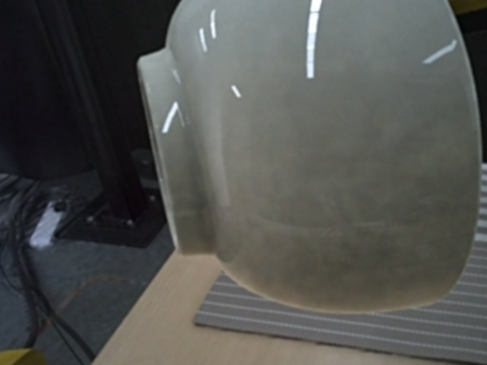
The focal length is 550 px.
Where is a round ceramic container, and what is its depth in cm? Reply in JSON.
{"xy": [304, 120], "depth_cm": 11.4}
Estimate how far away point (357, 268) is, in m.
0.130
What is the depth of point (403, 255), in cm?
12.8
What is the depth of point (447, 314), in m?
0.444
